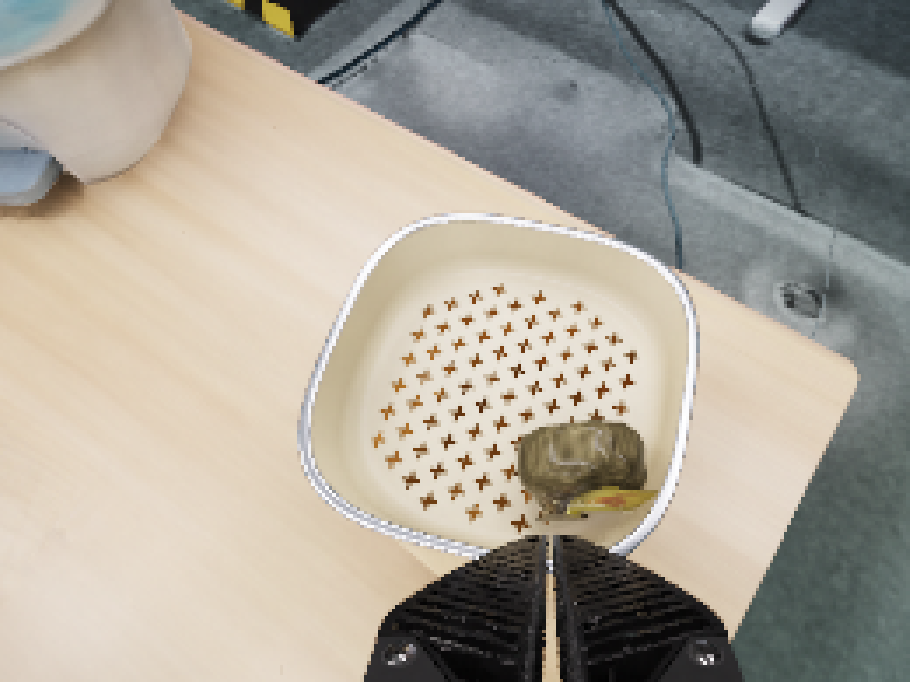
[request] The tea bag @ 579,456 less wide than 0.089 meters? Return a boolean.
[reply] true
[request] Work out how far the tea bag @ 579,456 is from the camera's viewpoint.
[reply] 0.219 meters
